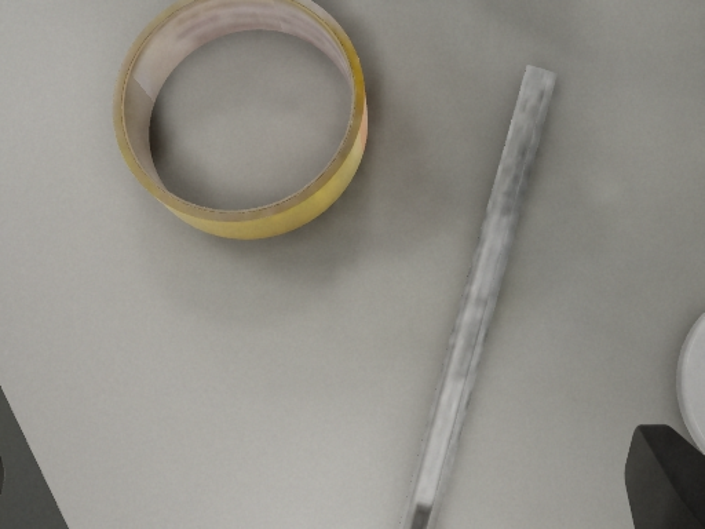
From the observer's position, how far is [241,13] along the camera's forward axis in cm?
30.7

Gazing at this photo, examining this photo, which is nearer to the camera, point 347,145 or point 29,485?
point 347,145

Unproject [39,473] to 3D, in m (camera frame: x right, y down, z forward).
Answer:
(-0.434, 0.289, 1.140)

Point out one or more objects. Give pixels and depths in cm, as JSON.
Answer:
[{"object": "long thin grey strip", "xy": [416, 502], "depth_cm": 28.3}, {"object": "yellow tape roll", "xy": [291, 17], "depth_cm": 30.3}]

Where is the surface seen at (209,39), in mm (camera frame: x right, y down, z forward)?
(-55, -87, 320)

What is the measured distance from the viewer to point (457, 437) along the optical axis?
0.29 metres

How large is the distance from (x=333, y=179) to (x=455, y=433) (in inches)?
3.88

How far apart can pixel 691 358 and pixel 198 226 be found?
0.590ft

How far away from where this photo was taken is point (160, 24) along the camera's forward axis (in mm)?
292

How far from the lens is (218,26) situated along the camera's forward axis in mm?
313

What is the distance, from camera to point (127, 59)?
0.29 m

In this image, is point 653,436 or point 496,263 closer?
point 653,436

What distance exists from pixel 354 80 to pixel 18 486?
1.04 meters

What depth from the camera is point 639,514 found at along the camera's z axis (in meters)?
0.11

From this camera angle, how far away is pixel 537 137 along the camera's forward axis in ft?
1.00

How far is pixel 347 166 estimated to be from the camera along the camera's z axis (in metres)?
0.29
